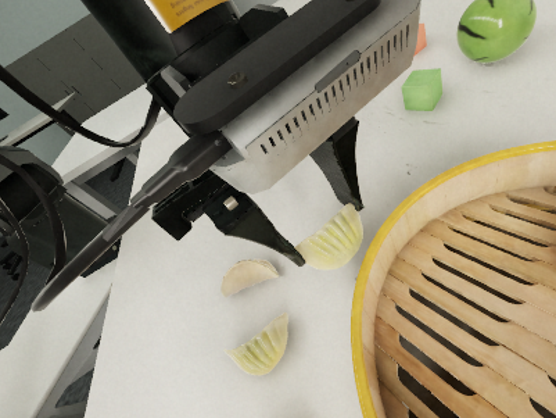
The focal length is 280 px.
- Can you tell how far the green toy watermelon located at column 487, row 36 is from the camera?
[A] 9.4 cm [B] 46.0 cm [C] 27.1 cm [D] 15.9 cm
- C
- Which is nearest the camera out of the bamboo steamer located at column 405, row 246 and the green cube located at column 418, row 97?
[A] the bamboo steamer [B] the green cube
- A
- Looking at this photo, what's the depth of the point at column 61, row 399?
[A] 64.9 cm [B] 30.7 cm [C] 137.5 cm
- C
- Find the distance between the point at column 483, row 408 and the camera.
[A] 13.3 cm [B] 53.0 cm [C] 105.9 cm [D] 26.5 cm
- A
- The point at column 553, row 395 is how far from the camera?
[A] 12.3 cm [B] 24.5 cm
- A
